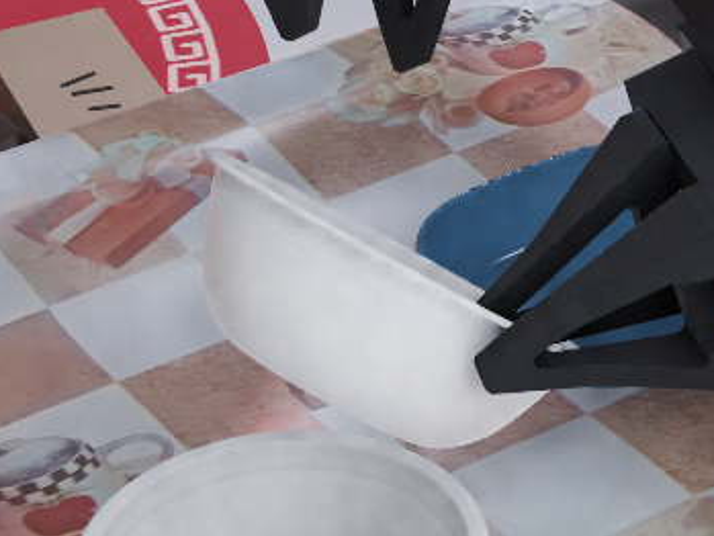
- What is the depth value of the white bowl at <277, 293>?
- 69.2 centimetres
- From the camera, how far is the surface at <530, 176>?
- 103.3 centimetres
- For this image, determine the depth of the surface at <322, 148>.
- 110.1 centimetres
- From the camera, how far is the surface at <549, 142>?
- 110.3 centimetres
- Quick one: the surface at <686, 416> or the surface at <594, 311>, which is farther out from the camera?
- the surface at <686, 416>
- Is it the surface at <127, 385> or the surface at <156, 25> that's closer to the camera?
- the surface at <127, 385>
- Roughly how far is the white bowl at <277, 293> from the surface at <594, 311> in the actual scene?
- 8.9 centimetres
